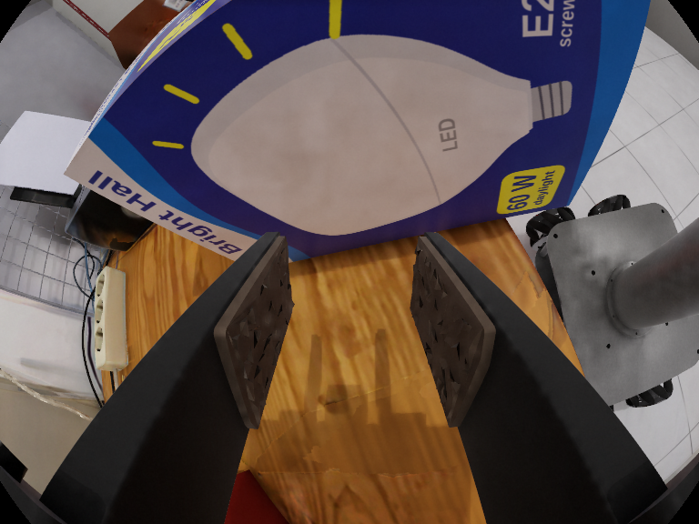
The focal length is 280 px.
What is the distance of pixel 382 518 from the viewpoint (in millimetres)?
144

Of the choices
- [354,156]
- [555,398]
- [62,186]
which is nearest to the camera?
[555,398]

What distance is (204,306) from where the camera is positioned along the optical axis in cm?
4.1

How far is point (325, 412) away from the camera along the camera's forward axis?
187mm

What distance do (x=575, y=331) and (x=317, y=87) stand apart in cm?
72.6

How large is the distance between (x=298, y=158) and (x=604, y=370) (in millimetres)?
772

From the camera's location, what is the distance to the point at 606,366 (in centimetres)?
44.7

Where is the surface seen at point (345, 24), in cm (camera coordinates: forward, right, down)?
(6.1, -0.1, -6.8)

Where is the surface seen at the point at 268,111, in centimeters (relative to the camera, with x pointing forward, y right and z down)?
(9.1, -3.0, -5.5)

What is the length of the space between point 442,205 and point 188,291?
271 millimetres

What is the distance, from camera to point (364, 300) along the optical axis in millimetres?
203

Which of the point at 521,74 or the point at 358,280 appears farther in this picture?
the point at 358,280

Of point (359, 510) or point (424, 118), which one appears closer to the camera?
point (424, 118)

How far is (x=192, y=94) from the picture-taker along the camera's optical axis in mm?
77

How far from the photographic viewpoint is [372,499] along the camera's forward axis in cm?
15.2

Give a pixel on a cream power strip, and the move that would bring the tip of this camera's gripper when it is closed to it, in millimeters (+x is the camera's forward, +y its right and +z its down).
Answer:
(113, 292), offset (241, -357, 42)

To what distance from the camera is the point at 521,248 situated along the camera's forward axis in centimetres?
17.1

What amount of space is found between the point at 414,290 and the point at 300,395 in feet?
0.524
